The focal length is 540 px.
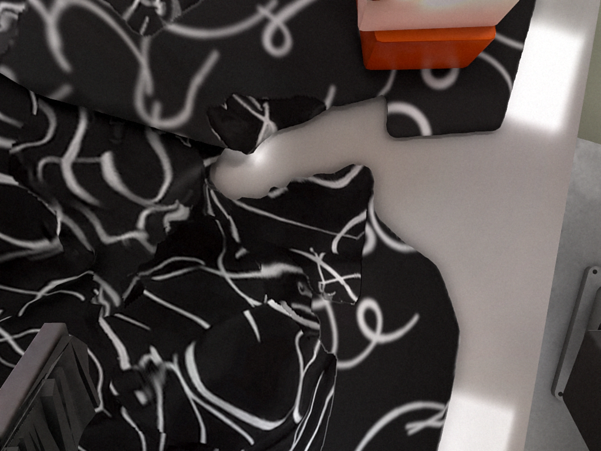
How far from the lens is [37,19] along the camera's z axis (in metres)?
0.322

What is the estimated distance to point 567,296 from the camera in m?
0.734

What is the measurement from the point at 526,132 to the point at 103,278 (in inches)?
11.02

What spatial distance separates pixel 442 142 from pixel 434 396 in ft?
0.522

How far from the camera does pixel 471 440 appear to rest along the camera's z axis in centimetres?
34.2

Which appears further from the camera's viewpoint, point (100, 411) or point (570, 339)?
point (570, 339)

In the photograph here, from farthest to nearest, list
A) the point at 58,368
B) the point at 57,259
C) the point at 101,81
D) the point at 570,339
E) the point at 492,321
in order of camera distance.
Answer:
the point at 570,339
the point at 492,321
the point at 101,81
the point at 57,259
the point at 58,368

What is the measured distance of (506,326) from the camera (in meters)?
0.344

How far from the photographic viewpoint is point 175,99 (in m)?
0.322

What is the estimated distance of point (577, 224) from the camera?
73.7 cm

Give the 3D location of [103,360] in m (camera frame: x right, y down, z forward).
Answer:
(-0.119, 0.082, 0.327)

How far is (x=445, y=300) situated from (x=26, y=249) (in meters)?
0.252

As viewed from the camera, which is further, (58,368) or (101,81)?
(101,81)

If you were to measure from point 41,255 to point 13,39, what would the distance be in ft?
0.432

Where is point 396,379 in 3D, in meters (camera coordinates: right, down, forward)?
(0.058, 0.093, 0.327)

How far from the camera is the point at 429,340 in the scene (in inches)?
13.13

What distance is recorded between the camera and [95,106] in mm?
323

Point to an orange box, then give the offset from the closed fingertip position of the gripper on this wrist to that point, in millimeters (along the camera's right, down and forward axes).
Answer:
[391, 43], offset (43, -126, 187)
